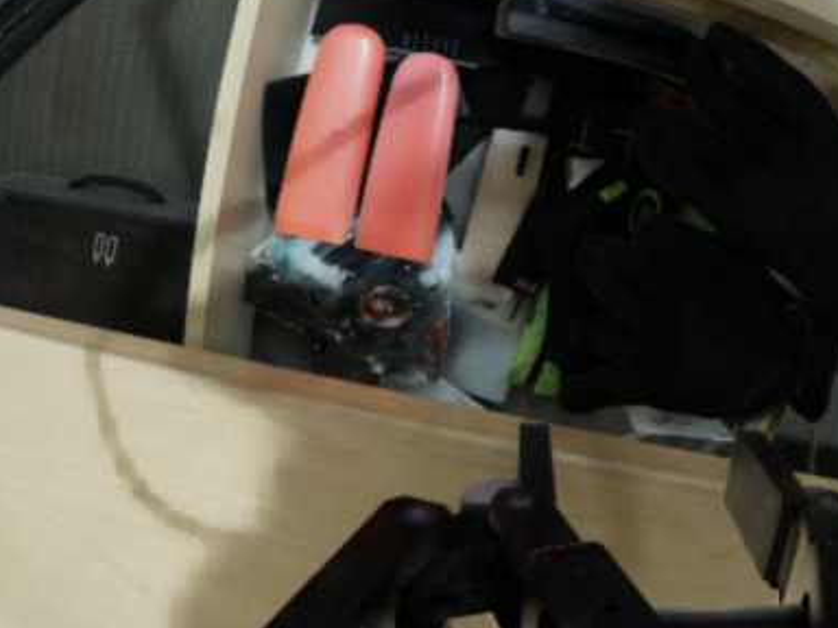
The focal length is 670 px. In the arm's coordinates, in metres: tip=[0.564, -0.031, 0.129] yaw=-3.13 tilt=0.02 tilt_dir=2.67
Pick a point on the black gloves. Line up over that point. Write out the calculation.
Black gloves: at (830, 249)
Going straight down, the gripper lands at: (570, 283)
Error right in the image ≈ 0.113 m
Error up in the image ≈ 0.042 m
Image right, in the arm's axes = (cos(yaw), sin(yaw)) = (cos(-3.13), sin(-3.13)) = (-1.000, -0.012)
Image up, in the arm's axes = (-sin(yaw), cos(yaw)) = (0.012, -1.000)
Move = error right · image right + error up · image up = 0.113 · (-1.000, -0.012) + 0.042 · (0.012, -1.000) = (-0.112, -0.043) m
New position = tip + move = (0.564, -0.031) + (-0.112, -0.043) = (0.452, -0.074) m
Distance to move = √((-0.112)² + (-0.043)²) = 0.120 m
Lined up already (within 0.02 m)? 0.120 ≥ 0.02, so no
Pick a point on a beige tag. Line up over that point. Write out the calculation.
Beige tag: at (516, 188)
Going straight down, the gripper lands at: (570, 283)
Error right in the image ≈ -0.032 m
Error up in the image ≈ 0.053 m
Image right, in the arm's axes = (cos(yaw), sin(yaw)) = (cos(-3.13), sin(-3.13)) = (-1.000, -0.012)
Image up, in the arm's axes = (-sin(yaw), cos(yaw)) = (0.012, -1.000)
Move = error right · image right + error up · image up = -0.032 · (-1.000, -0.012) + 0.053 · (0.012, -1.000) = (0.033, -0.053) m
New position = tip + move = (0.564, -0.031) + (0.033, -0.053) = (0.597, -0.084) m
Distance to move = √(0.033² + (-0.053)²) = 0.062 m
Lined up already (within 0.02 m)? 0.062 ≥ 0.02, so no
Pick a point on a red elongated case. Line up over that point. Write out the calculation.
Red elongated case: at (304, 206)
Going straight down, the gripper lands at: (570, 283)
Error right in the image ≈ -0.144 m
Error up in the image ≈ 0.046 m
Image right, in the arm's axes = (cos(yaw), sin(yaw)) = (cos(-3.13), sin(-3.13)) = (-1.000, -0.012)
Image up, in the arm's axes = (-sin(yaw), cos(yaw)) = (0.012, -1.000)
Move = error right · image right + error up · image up = -0.144 · (-1.000, -0.012) + 0.046 · (0.012, -1.000) = (0.145, -0.044) m
New position = tip + move = (0.564, -0.031) + (0.145, -0.044) = (0.709, -0.075) m
Distance to move = √(0.145² + (-0.044)²) = 0.152 m
Lined up already (within 0.02 m)? 0.152 ≥ 0.02, so no
